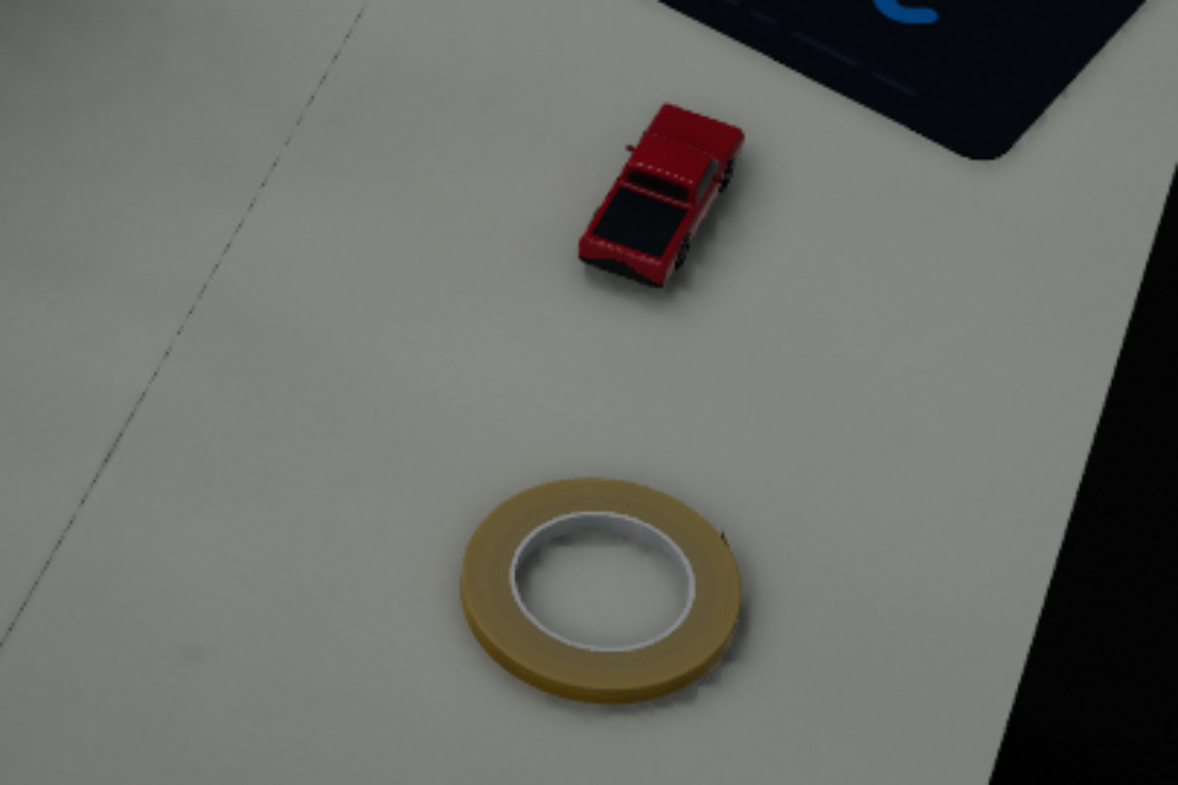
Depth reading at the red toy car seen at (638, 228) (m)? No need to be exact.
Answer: 1.8
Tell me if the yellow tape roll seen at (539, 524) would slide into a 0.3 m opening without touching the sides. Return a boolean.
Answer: true
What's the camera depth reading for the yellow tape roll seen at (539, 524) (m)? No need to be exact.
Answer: 1.7
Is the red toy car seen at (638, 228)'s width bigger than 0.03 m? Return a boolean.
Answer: true
